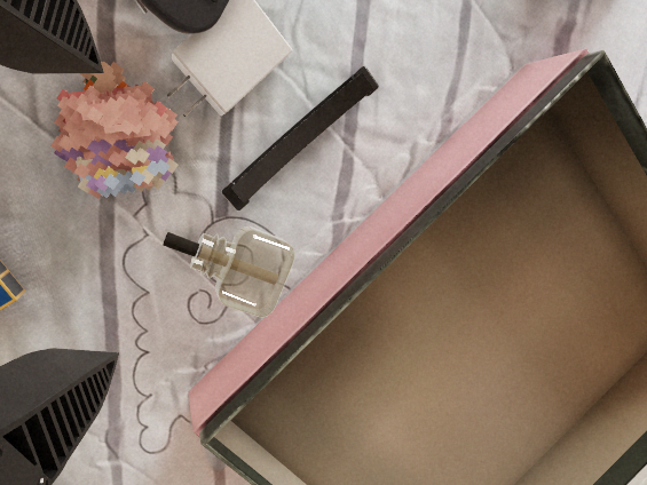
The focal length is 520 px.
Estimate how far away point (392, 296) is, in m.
0.33
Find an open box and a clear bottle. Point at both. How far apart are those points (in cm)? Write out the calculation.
Open box: pixel (545, 359), depth ≈ 36.9 cm
Clear bottle: pixel (266, 275), depth ≈ 27.3 cm
Gap across the image ≈ 20.1 cm
Depth gap = 36.9 - 27.3 = 9.6 cm
Straight-line distance = √(gap across the image² + depth gap²) = √(20.1² + 9.6²) = 22.3 cm
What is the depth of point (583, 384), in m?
0.38
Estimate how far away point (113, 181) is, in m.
0.24
